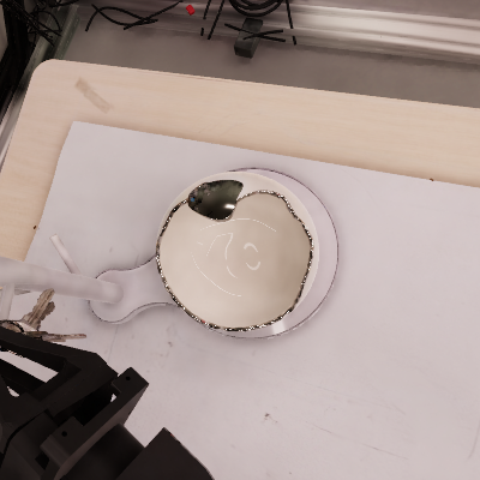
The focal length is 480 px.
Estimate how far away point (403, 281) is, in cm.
42.8
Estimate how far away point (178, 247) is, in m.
0.450
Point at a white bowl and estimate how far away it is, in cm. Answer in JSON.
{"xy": [245, 252], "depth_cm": 45.6}
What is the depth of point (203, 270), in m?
0.459
